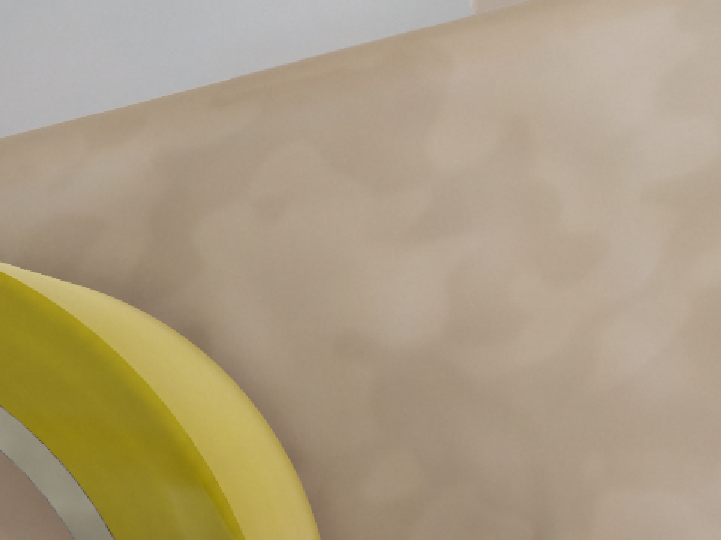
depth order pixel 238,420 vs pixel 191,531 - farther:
Pixel 238,420.
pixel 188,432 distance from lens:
8.8 centimeters.
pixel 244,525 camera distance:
8.7 centimeters.
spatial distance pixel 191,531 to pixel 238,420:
2.8 centimeters.
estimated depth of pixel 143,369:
9.1 centimeters.
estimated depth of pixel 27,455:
8.7 centimeters.
